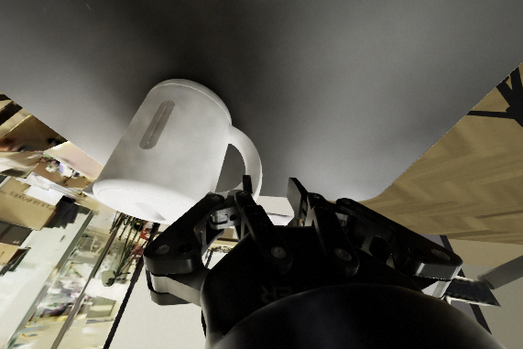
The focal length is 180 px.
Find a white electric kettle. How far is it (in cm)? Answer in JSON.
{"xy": [197, 121], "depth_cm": 20.5}
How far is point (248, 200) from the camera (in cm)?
11.6
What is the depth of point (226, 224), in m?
0.12
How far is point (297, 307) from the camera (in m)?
0.04
